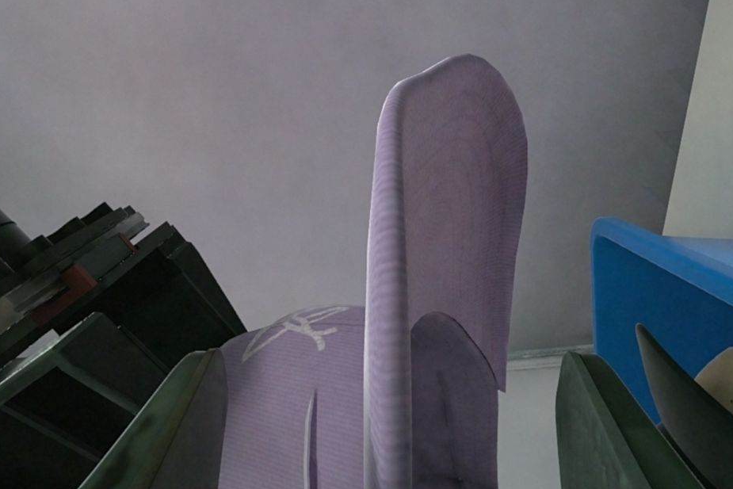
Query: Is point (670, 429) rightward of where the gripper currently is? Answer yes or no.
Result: yes
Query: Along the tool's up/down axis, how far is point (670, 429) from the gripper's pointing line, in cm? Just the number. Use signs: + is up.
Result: -19.9
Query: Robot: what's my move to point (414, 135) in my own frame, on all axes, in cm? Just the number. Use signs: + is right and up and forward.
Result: +0.4, +3.5, +4.8
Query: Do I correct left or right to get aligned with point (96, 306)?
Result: left
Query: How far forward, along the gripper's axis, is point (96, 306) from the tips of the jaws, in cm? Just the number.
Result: 10.2
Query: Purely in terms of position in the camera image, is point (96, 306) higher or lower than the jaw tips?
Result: higher
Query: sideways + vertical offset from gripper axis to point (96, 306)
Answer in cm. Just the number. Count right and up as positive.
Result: -10.4, -4.0
